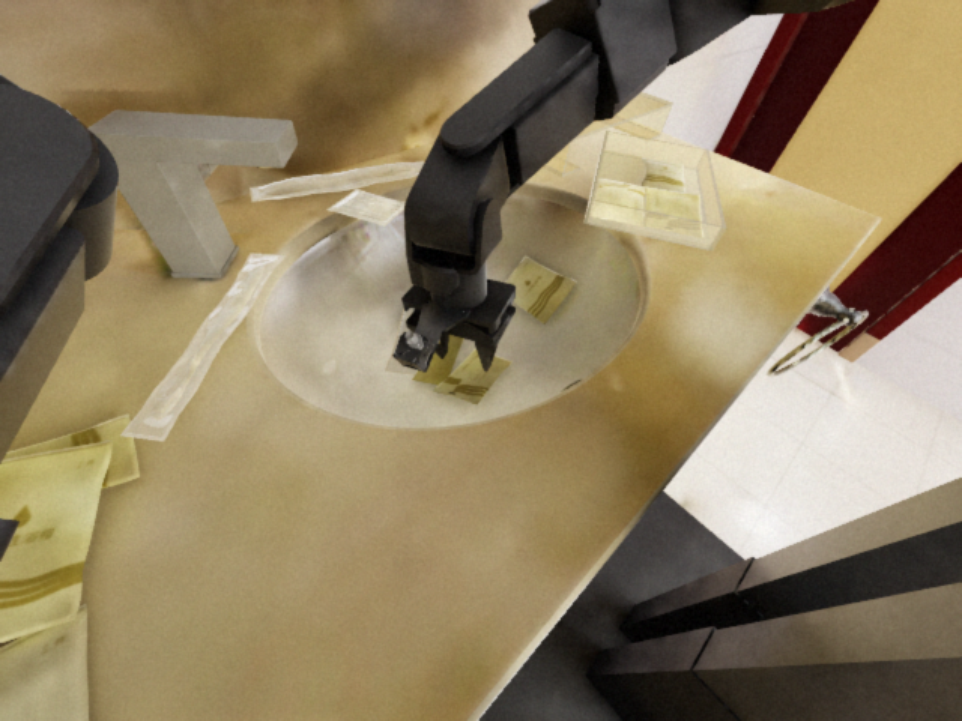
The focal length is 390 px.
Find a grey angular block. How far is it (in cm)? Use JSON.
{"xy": [143, 140], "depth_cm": 27.5}
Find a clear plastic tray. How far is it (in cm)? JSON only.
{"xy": [614, 153], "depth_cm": 60.9}
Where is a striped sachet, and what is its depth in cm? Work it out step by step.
Position in the image: (541, 299)
Opposite edges: (522, 307), (550, 270)
Apparent size = √((550 - 522)² + (307 - 270)²) = 46 px
Physical size ≈ 6.9 cm
Depth = focal length × physical size / apparent size = 390 × 6.9 / 46 = 58.5 cm
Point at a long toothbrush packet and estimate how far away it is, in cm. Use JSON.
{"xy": [366, 174], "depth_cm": 48.4}
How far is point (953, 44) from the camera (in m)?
0.98
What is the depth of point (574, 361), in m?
0.46
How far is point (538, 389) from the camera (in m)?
0.45
